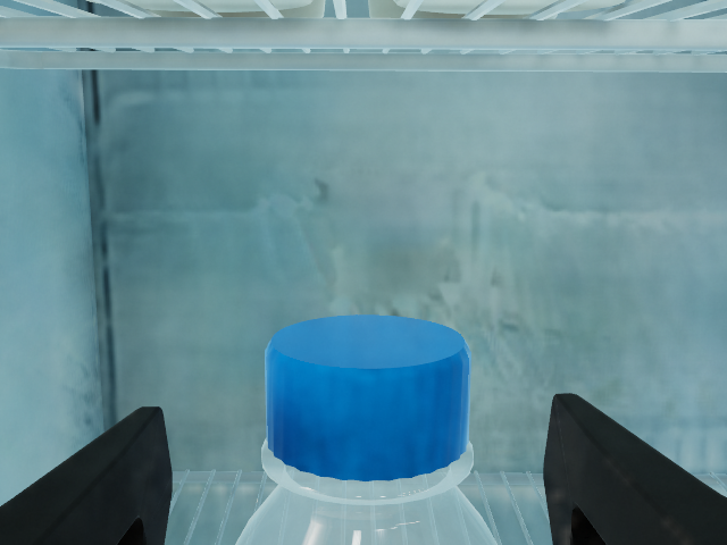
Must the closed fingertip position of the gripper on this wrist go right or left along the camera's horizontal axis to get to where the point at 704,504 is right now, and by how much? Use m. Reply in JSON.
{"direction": "right", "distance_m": 0.031}

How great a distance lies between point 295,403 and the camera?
11.4 cm

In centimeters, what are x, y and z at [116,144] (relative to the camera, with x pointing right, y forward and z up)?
(-13.7, 46.7, 7.1)

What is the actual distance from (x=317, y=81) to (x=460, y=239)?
119 millimetres

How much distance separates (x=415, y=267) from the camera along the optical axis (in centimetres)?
48.2

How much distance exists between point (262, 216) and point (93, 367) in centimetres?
13.0

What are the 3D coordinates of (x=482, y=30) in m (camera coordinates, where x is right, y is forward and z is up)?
(0.026, 0.188, 0.054)

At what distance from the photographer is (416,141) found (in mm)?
468

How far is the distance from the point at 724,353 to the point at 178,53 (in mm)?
357

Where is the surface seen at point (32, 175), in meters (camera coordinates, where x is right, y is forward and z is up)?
(-0.153, 0.389, 0.045)

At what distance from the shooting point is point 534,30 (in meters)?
0.188

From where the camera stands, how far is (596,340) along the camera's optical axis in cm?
49.2

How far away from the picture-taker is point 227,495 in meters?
0.509

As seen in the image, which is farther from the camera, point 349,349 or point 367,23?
point 367,23

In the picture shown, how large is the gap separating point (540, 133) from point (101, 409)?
299mm

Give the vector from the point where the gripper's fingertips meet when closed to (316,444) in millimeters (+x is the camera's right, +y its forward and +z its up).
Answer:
(-5, 0, -1)

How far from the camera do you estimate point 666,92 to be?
46.4 cm

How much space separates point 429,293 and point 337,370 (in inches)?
14.86

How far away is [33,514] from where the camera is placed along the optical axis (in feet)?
0.253

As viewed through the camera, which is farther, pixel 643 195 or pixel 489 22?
pixel 643 195

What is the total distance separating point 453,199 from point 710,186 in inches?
5.72

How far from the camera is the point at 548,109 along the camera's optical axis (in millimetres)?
465

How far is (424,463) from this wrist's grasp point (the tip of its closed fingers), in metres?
0.010

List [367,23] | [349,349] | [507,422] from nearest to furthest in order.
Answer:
[349,349] < [367,23] < [507,422]

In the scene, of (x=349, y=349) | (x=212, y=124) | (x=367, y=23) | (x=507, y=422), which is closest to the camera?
(x=349, y=349)

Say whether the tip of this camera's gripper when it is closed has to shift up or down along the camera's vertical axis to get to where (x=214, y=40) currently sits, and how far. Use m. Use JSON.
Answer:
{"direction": "up", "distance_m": 0.074}
